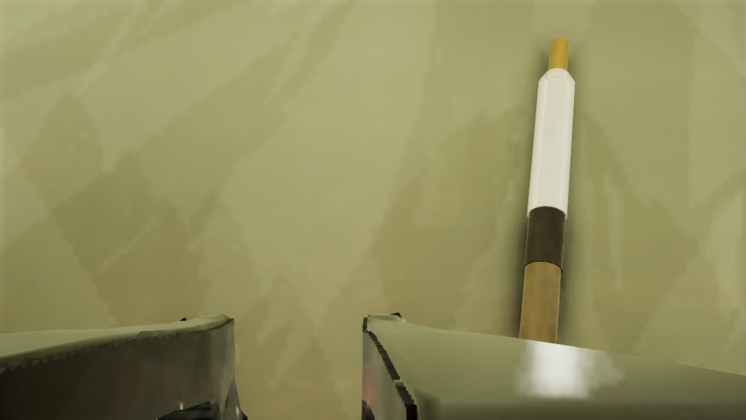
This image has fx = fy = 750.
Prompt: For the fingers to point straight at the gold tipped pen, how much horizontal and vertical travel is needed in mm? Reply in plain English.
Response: That's 51 millimetres to the right and 0 millimetres up.

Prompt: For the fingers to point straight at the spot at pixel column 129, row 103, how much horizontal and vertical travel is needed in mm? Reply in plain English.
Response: That's 59 millimetres to the left and 21 millimetres up.

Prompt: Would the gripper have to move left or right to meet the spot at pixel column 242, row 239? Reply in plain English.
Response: I'm going with left.

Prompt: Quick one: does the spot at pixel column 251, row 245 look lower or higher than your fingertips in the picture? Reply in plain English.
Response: In the picture, the spot at pixel column 251, row 245 appears higher than the fingertips.

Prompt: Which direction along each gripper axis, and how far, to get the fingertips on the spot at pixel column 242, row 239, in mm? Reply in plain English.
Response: In the gripper's own frame, the offset from the fingertips to the spot at pixel column 242, row 239 is 24 millimetres to the left, 10 millimetres down and 91 millimetres forward.

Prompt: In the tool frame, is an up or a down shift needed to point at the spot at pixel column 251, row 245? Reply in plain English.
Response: To aim directly at the spot at pixel column 251, row 245, the end effector must shift, in its own frame, down.

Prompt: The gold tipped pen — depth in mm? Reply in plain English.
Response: 186 millimetres.

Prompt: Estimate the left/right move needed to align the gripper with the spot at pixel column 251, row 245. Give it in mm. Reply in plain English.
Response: My estimate is 21 millimetres to the left.

